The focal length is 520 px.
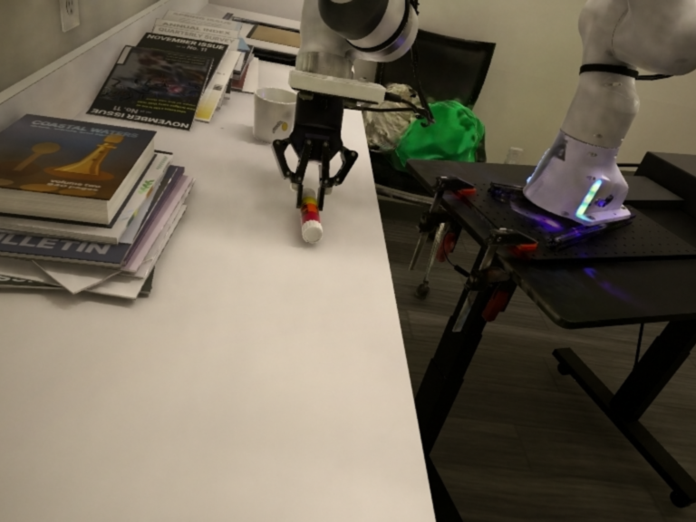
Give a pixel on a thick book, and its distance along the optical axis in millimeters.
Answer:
[69, 178], 618 millimeters

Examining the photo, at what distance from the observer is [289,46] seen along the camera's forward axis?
1.76 m

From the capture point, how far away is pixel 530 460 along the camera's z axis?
162.7 cm

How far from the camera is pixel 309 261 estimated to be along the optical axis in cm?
73.2

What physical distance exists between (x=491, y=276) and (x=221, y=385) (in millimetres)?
618

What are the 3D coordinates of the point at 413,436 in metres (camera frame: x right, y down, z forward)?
(0.064, 0.173, 0.519)

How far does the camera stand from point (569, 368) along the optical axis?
1925 millimetres

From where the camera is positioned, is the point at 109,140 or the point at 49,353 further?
the point at 109,140

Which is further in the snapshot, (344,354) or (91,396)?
(344,354)

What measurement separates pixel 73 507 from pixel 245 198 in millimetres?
536

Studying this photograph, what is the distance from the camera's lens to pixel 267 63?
5.028 feet

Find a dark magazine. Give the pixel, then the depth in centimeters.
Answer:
(134, 72), 109.7 centimeters

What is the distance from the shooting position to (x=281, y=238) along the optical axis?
0.77m

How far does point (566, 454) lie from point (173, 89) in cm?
155.4

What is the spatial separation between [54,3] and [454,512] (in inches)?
54.75

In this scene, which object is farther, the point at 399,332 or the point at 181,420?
the point at 399,332

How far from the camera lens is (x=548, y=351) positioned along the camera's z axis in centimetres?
209.8

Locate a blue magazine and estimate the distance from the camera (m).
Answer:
[27,249], 0.570 m

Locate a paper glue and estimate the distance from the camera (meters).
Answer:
(308, 228), 0.747 meters

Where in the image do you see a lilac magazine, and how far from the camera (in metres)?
(137, 256), 0.616 metres

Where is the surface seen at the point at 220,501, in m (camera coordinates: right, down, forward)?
(-0.104, 0.196, 0.421)

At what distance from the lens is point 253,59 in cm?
150.2

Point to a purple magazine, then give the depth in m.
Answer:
[170,187], 0.758 m
